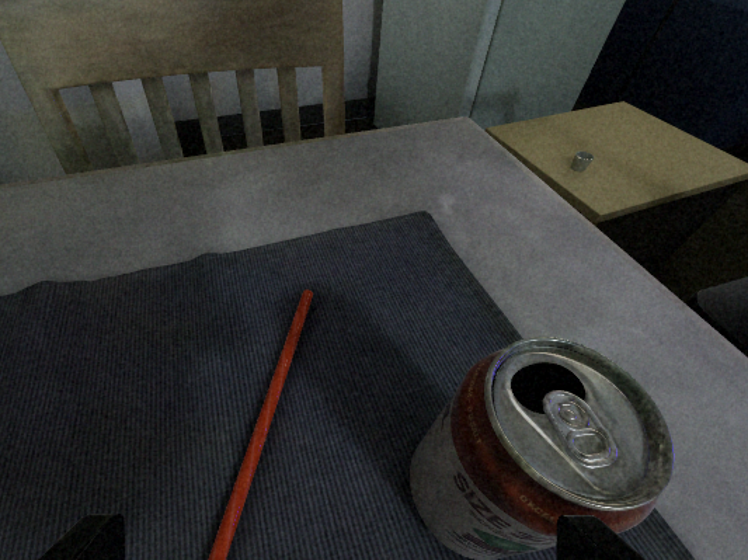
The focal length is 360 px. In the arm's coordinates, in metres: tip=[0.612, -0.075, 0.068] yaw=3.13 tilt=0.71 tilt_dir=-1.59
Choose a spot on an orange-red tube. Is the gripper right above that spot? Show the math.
Orange-red tube: at (240, 491)
Where the gripper would land: (332, 555)
Gap right in the picture ≈ -0.051 m
Gap up in the picture ≈ 0.026 m
Picture right, in the arm's axes = (cos(yaw), sin(yaw)) = (cos(3.13), sin(3.13)) = (-1.000, 0.012)
Picture up, in the arm's axes = (-sin(yaw), cos(yaw)) = (-0.012, -1.000)
Move = gap right * picture right + gap up * picture up = -0.051 * (-1.000, 0.012) + 0.026 * (-0.012, -1.000) = (0.051, -0.027) m
Target = tip + move = (0.612, -0.075) + (0.051, -0.027) = (0.663, -0.102) m
Distance to move = sqrt(0.051^2 + (-0.027)^2) = 0.058 m
Lined up (within 0.02 m)? 0.058 >= 0.02, so no
